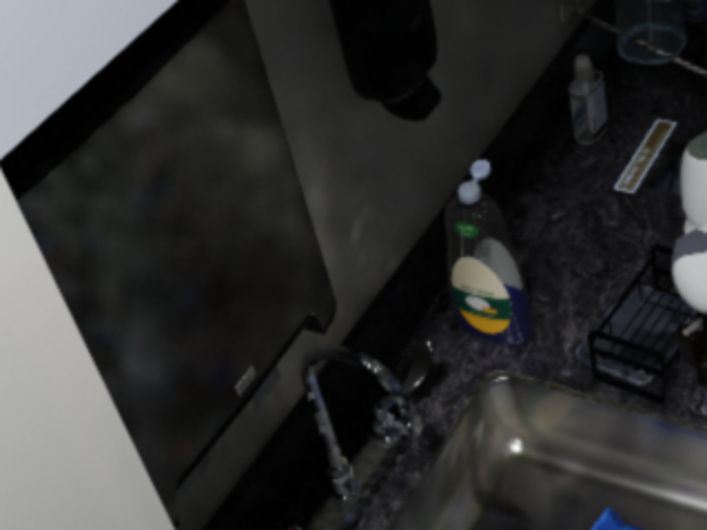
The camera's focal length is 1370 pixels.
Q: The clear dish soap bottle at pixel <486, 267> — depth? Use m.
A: 1.78 m
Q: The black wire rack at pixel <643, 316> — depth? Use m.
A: 1.86 m
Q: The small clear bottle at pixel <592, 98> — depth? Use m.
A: 2.11 m
